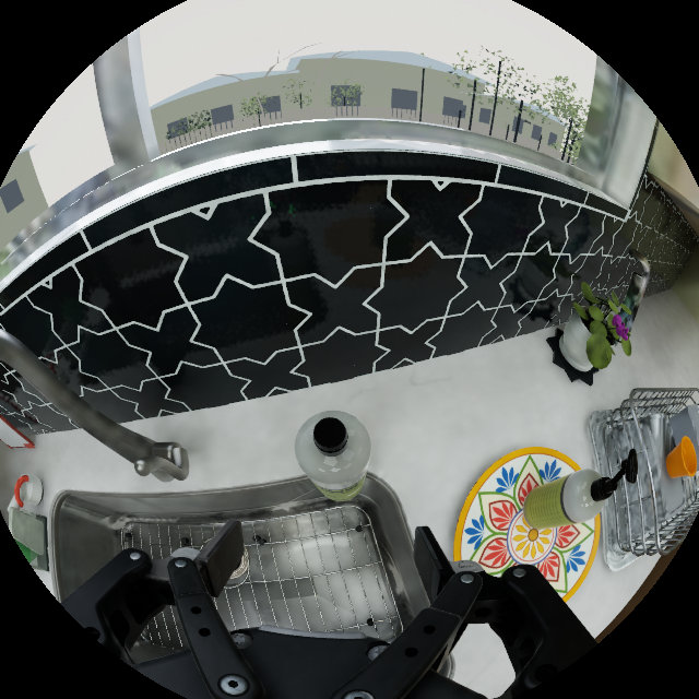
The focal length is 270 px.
> What two moves in the plane perpendicular to the gripper's axis would put the TCP in line with the dish soap bottle at (x=322, y=469)?
0.9 cm left, then 1.8 cm up
> how far is the soap pump bottle at (x=575, y=486) in front of gripper along the direction its pointing
[A] 18.3 cm
[B] 83.5 cm
[C] 39.0 cm
[D] 8.5 cm
D
> Left or right of the gripper: the soap pump bottle at (x=575, y=486)?
[A] left
[B] right
B
> Is the fingertip distance to the surface at (x=225, y=418) shorter than 20 cm?
[A] No
[B] Yes
A
